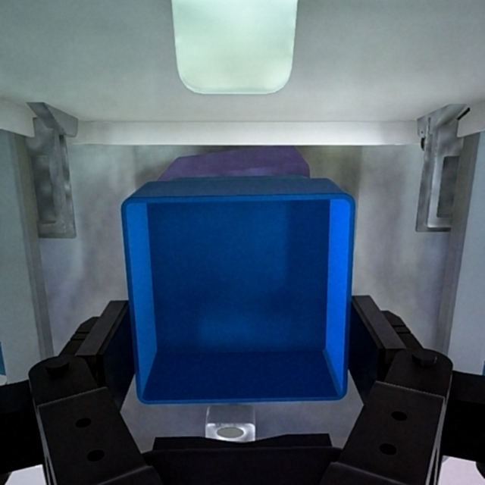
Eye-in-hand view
**Question:** How much is the width of the blue box at (221, 296)?
Options: 3.3 cm | 6.6 cm
**Answer:** 6.6 cm

